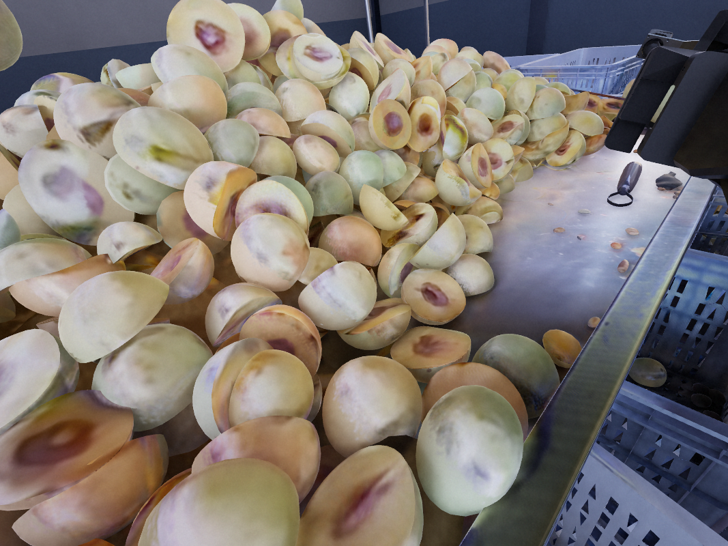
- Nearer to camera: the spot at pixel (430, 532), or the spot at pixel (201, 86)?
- the spot at pixel (430, 532)
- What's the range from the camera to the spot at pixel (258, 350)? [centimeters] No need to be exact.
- 23 cm
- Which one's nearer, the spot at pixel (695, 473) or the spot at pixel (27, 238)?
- the spot at pixel (27, 238)
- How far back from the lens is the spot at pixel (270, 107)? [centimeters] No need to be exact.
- 40 cm
